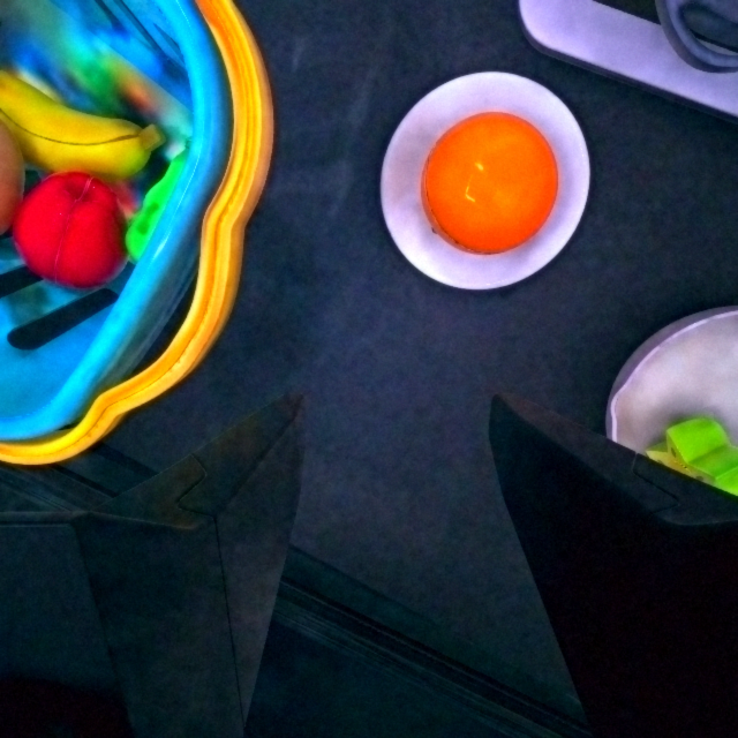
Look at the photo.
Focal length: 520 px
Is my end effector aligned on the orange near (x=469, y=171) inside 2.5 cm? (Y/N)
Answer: N
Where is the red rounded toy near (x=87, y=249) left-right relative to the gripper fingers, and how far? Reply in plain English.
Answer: 13.9 cm to the left, approximately.
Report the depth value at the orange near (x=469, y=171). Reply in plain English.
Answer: 21.0 cm.
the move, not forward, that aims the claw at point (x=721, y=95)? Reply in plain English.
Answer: Jog 14.1 cm to the right and 7.1 cm up.
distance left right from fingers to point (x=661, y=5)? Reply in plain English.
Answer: That's 9.1 cm to the right.
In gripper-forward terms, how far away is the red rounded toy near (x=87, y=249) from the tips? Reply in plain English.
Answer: Around 15.8 cm to go.
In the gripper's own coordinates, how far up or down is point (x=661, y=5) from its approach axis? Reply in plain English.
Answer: The TCP, moving up or down in the tool frame to center on point (x=661, y=5), needs to go 9.4 cm up.
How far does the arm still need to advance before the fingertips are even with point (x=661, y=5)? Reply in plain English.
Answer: Estimated 10.4 cm.
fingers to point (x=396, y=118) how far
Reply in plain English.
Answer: Roughly 20.3 cm.
